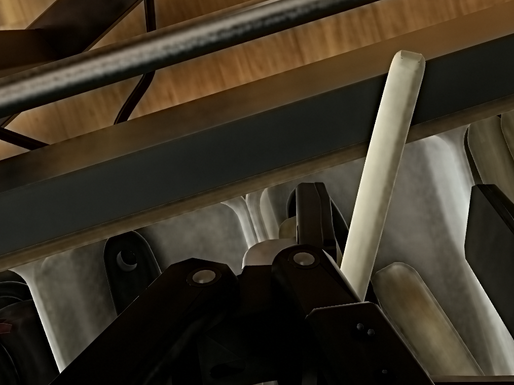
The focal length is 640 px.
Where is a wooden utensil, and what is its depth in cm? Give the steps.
Pixel: (420, 324)
Edges: (406, 340), (445, 314)
Size in pixels = √((445 - 406)² + (340 - 314)²) = 47 px
True size ≈ 2.3 cm
Depth = focal length × true size / size in pixels = 640 × 2.3 / 47 = 31.3 cm
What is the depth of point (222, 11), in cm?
23.3
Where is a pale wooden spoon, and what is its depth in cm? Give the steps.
Pixel: (384, 149)
Edges: (363, 170), (395, 178)
Size in pixels = √((395 - 363)² + (178 - 170)²) = 33 px
True size ≈ 1.0 cm
Depth = focal length × true size / size in pixels = 640 × 1.0 / 33 = 19.4 cm
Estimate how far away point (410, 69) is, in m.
0.180
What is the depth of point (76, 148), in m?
0.277
